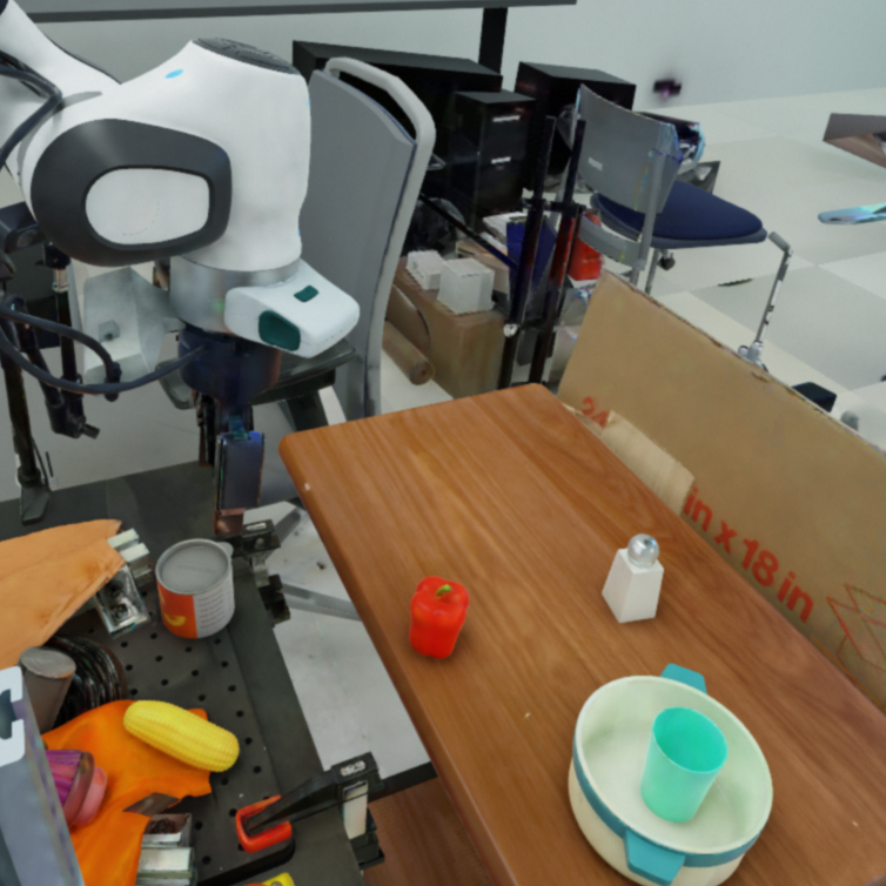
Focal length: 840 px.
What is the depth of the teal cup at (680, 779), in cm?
55.5
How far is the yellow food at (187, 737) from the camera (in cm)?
62.1
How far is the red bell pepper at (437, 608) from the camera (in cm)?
67.8
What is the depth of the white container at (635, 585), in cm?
68.4
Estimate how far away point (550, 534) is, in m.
0.819
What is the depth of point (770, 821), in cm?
58.0
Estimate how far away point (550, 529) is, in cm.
82.4
